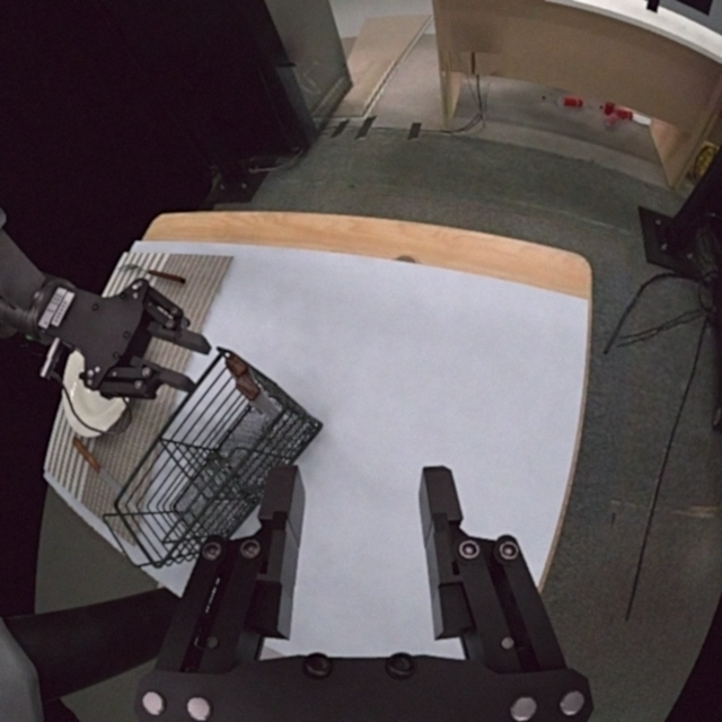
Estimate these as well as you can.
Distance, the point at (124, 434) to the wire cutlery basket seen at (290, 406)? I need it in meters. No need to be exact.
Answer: roughly 0.34 metres
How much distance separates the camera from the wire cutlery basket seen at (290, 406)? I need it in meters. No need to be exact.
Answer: roughly 0.29 metres
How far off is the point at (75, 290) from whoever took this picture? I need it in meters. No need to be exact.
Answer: roughly 0.21 metres
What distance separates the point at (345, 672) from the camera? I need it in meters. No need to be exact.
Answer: roughly 0.05 metres
